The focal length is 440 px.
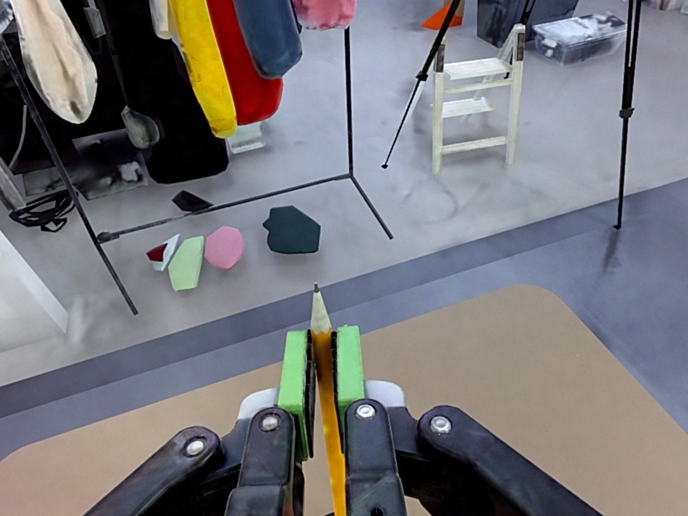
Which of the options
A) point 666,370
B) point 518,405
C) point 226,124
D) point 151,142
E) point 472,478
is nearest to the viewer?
point 472,478

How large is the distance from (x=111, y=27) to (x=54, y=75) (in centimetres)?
19.6

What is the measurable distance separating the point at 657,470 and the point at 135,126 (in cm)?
132.4

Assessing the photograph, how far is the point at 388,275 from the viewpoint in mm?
1724

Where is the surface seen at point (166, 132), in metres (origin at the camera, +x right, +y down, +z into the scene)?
(-0.553, -0.388, 1.339)

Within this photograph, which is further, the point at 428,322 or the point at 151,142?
the point at 151,142

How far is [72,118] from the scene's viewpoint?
117.6 cm

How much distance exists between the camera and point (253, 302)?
1.669 m

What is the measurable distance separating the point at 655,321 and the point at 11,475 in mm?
1749

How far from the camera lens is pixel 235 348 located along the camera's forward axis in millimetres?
1529

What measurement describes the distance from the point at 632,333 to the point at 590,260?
1.092 ft

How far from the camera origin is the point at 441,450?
0.104m

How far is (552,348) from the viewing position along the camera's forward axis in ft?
1.479

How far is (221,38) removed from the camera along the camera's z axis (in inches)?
45.40

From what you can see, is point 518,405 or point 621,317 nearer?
point 518,405

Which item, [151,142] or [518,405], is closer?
[518,405]

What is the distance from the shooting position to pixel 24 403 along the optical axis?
56.10 inches

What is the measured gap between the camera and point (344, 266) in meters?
1.773

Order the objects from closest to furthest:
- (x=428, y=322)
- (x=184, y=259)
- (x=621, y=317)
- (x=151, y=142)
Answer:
(x=428, y=322), (x=151, y=142), (x=621, y=317), (x=184, y=259)

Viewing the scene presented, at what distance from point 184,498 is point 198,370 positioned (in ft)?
4.809

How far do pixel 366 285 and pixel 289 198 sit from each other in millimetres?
675

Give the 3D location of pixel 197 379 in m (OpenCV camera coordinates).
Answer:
(-0.490, 0.405, 1.452)

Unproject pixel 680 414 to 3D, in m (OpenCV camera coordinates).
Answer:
(0.957, 0.445, 1.288)
